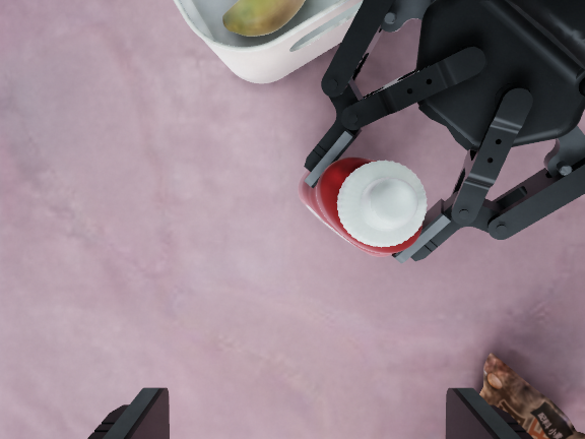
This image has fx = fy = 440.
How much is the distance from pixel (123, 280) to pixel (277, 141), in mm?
170
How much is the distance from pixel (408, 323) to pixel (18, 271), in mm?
322
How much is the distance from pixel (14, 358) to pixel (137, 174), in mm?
183
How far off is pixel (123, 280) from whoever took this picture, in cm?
36.4
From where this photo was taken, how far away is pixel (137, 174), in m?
0.361
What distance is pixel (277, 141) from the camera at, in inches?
14.1
